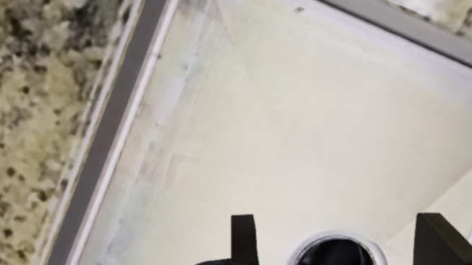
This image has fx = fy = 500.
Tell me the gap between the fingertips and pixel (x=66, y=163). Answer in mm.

Roughly 227 mm.

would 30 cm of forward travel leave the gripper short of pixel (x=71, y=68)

No.

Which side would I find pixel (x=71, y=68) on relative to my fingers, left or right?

Left.

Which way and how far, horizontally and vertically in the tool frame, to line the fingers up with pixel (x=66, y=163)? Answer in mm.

Left: 146 mm and down: 24 mm.

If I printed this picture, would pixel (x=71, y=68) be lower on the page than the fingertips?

No.

